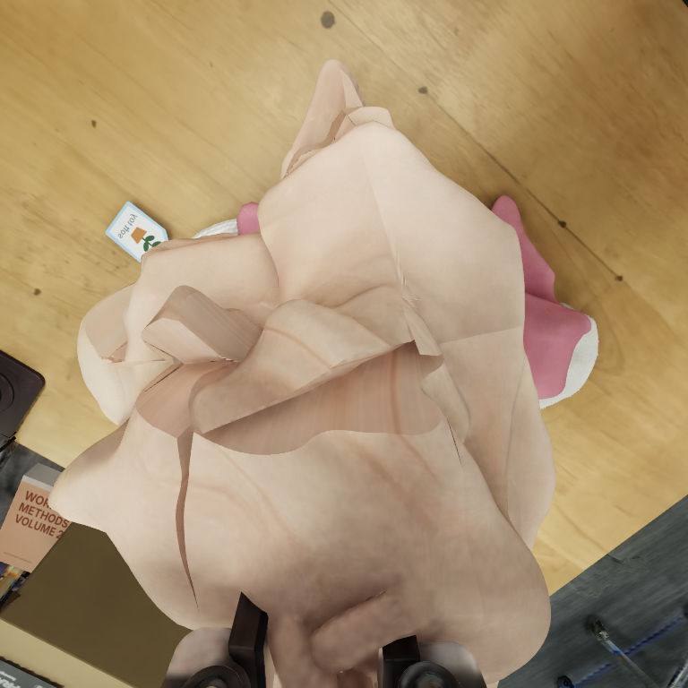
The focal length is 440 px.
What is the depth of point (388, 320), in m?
0.12
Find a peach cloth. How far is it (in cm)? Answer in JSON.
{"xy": [339, 422], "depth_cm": 10.5}
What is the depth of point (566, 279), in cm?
35.6
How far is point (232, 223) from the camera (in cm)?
32.9
